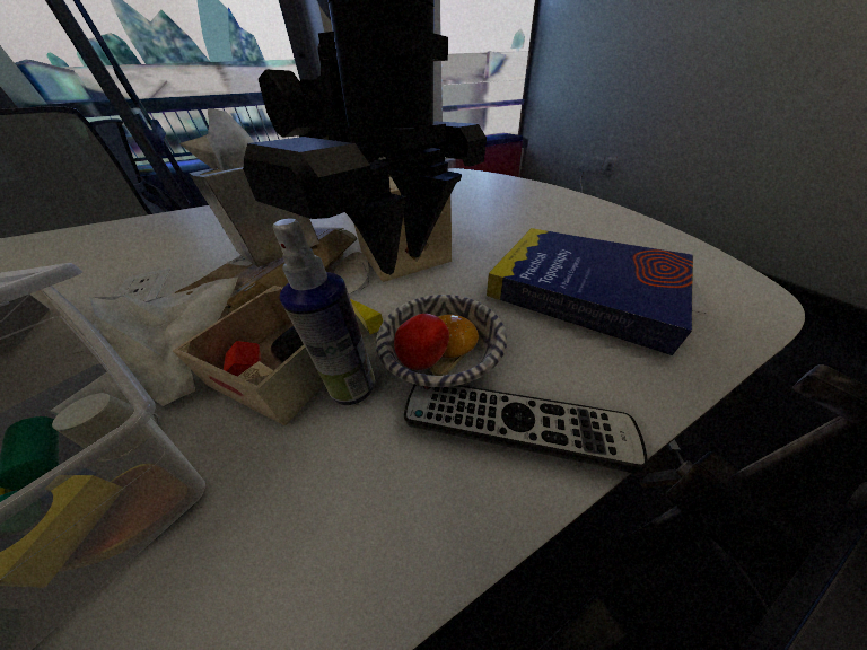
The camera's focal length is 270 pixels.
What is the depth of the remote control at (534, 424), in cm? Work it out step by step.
True span ≈ 20.7 cm
Edges: (407, 400), (645, 445)
Apparent span = √((645 - 407)² + (445 - 400)²) = 242 px
Distance = focal length · true span / apparent span = 270 · 20.7 / 242 = 23.1 cm
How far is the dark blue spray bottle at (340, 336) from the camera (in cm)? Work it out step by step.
True span ≈ 4.8 cm
Edges: (306, 348), (359, 330)
Apparent span = √((359 - 306)² + (348 - 330)²) = 56 px
Distance = focal length · true span / apparent span = 270 · 4.8 / 56 = 23.1 cm
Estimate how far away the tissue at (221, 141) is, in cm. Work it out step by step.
True span ≈ 7.9 cm
Edges: (204, 163), (237, 123)
Apparent span = √((237 - 204)² + (163 - 123)²) = 52 px
Distance = focal length · true span / apparent span = 270 · 7.9 / 52 = 41.0 cm
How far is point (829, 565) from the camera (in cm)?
7.8
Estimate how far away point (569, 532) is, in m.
0.796
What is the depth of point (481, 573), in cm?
18.6
